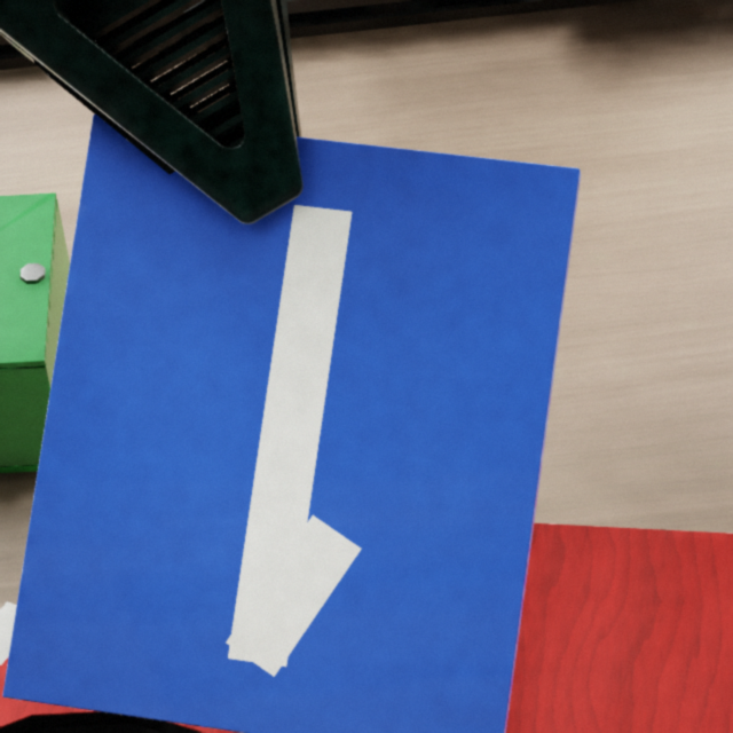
i need the depth for the blue plate at (351,343)
Answer in millimeters. Say it as you would aloud.
Five hundred forty-five millimetres.
Guess how far the spot at (307,577) is from the lens. Answer in millimeters. Say it as you would aloud.
Five hundred forty millimetres.
Tell me: the spot at (709,85) or the spot at (355,617), which is nearer the camera?
The spot at (355,617).
So how far away from us is the spot at (631,657) in this picture in millimeters? Say it as you would aloud.
Five hundred seventy-seven millimetres.
How much farther into the scene does the spot at (605,194) lie than the spot at (80,376) in millimeters? Say it as you would aloud.
Two hundred eighty millimetres.
